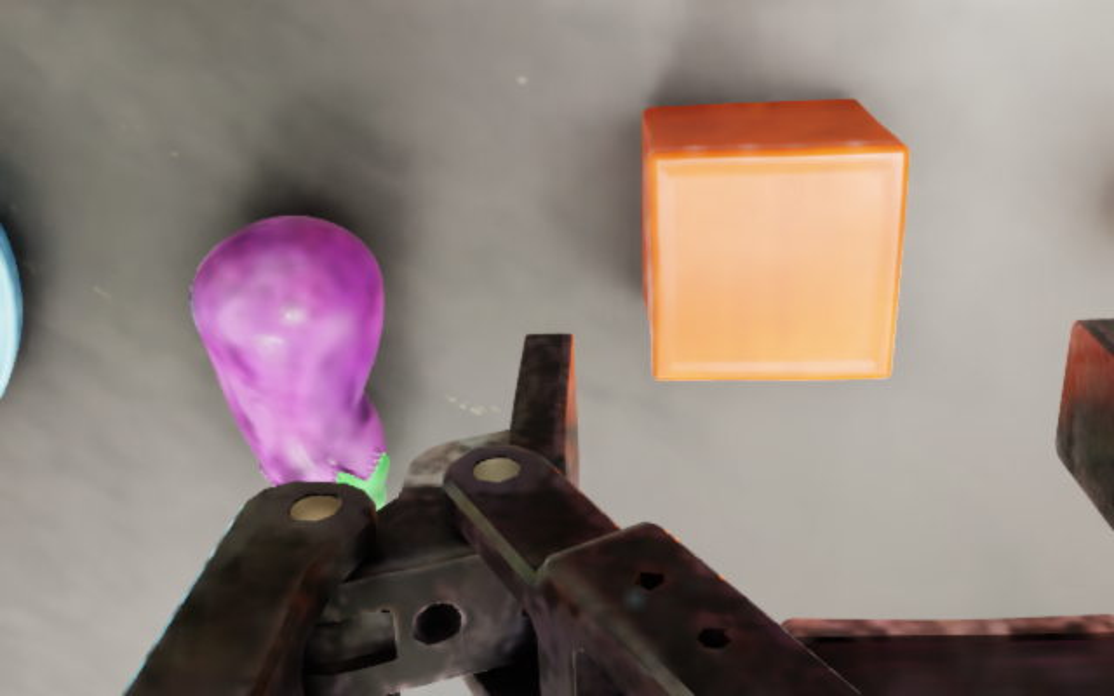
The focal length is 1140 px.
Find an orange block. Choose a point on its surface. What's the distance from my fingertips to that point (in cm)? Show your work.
Where the fingertips would meet: pixel (808, 368), depth ≈ 17.1 cm
Orange block: pixel (740, 206), depth ≈ 21.1 cm
Ahead = object depth − fingertip depth = 21.1 − 17.1 = 4.0 cm
Right of the fingertips ≈ -0.4 cm
Down from the fingertips ≈ -2.9 cm
Total distance = √(ahead² + right² + down²) = √(4.0² + (-0.4)² + (-2.9)²) = 5.0 cm
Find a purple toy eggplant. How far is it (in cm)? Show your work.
Position in the image: (307, 385)
Edge pixels: (214, 367), (374, 361)
Span in pixels = √((374 − 214)² + (367 − 361)²) = 160 px
Actual span ≈ 3.4 cm
Distance from the camera = focal length × actual span ÷ span in pixels = 1140 × 3.4 ÷ 160 = 24.2 cm
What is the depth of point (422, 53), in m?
0.246
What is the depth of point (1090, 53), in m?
0.241
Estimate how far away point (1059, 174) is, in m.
0.252
